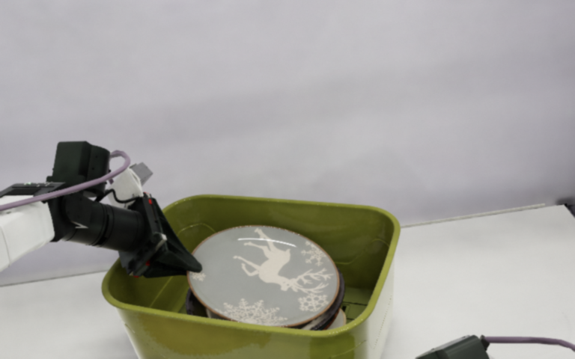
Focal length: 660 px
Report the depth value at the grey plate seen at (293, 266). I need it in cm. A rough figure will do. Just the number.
98
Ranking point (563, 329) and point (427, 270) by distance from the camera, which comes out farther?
point (427, 270)
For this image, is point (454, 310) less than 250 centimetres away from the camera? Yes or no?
yes
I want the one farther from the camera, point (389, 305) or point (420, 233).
point (420, 233)
